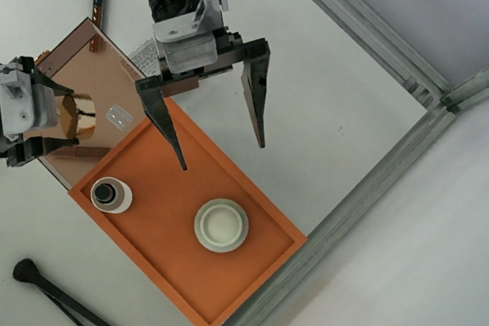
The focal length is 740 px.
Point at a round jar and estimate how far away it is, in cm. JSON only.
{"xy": [228, 226], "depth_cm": 81.7}
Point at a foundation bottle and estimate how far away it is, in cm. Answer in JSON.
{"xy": [107, 196], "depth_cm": 75.9}
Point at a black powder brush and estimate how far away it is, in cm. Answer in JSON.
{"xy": [20, 274], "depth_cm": 104.8}
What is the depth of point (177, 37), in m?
0.62
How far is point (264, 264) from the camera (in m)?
0.85
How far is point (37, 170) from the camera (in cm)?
108.0
